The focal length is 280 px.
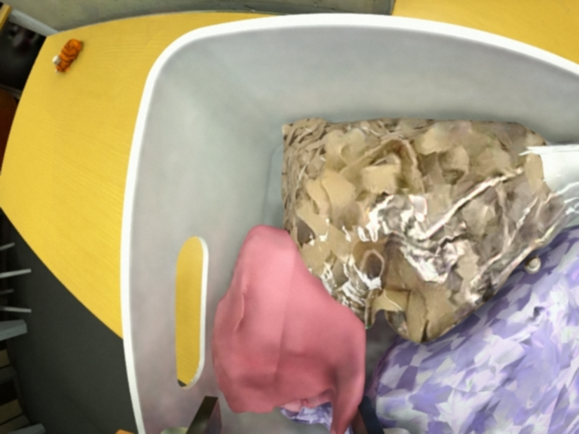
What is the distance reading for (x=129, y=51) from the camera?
1.040 ft

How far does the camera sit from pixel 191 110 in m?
0.131

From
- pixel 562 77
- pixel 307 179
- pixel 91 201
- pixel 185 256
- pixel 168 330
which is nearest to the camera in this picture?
pixel 562 77

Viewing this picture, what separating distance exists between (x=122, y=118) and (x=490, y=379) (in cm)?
43.6

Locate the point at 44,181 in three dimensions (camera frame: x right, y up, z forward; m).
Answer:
(-0.444, 0.063, 0.364)

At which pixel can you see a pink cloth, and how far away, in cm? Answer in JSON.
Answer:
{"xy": [292, 336], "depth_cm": 14.7}

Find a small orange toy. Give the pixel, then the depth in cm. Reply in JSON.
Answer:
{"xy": [68, 56], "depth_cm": 34.3}

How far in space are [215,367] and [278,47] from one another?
17.7 cm

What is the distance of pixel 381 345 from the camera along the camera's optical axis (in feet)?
0.753

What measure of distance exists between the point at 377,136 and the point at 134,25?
0.427 m

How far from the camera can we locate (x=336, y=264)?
144mm

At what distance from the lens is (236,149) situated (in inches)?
7.34

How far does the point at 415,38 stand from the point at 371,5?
0.651 feet

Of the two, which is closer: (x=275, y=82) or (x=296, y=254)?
(x=275, y=82)

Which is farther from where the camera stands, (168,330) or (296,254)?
(296,254)

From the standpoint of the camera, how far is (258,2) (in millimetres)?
263

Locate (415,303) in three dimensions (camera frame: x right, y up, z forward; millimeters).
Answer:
(63, -43, 125)

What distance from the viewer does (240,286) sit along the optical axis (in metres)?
0.156

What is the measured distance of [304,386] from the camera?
143mm
